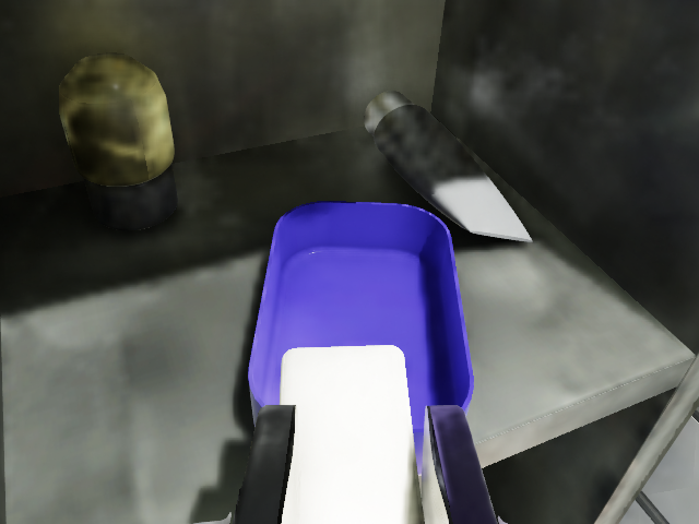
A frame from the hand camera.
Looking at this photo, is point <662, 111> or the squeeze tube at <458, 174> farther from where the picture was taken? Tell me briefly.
The squeeze tube at <458, 174>, I'd say.

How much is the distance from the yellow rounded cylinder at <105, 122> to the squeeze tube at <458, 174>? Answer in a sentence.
It's about 14.9 cm.

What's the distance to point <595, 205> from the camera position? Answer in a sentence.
I'd estimate 25.8 cm.

